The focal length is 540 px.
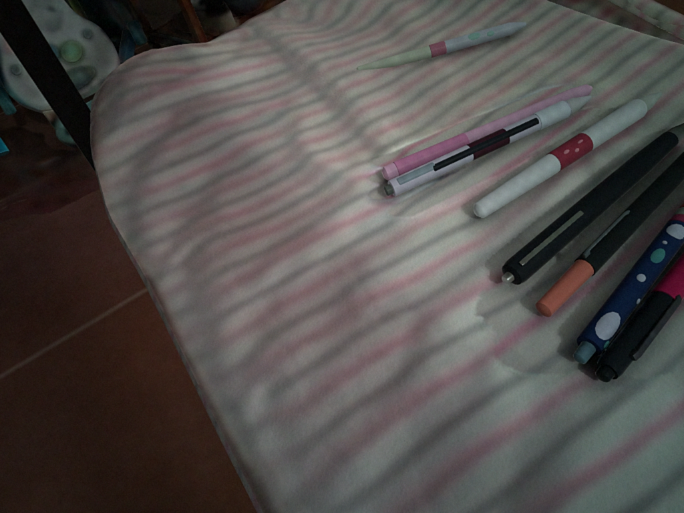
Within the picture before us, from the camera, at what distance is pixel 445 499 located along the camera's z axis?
0.623 feet

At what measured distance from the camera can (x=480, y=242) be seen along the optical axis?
27.2 centimetres

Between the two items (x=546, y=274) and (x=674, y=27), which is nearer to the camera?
(x=546, y=274)

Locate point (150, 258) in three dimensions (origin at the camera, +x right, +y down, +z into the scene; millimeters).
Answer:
(-113, 1, 318)

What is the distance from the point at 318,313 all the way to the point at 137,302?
2.680ft

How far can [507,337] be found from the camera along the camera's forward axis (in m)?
0.23

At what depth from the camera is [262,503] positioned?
0.20 m

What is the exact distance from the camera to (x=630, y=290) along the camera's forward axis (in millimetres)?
220

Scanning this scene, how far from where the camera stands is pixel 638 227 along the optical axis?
0.814 feet

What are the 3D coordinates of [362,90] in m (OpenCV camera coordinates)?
(0.015, -0.122, 0.394)

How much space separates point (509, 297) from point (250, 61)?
0.31 m

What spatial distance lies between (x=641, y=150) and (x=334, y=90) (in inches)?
8.50

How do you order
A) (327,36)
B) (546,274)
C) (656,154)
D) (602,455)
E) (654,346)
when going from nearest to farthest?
1. (602,455)
2. (654,346)
3. (546,274)
4. (656,154)
5. (327,36)

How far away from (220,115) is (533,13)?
0.840 ft

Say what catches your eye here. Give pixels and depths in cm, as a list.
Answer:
- black pen (625, 224): 24.5 cm
- white pen (573, 150): 28.7 cm
- navy pen (673, 230): 23.5 cm
- pale pen (409, 57): 40.8 cm

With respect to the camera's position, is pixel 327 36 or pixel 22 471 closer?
pixel 327 36

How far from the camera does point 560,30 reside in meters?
0.40

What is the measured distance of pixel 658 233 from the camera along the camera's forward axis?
240 mm
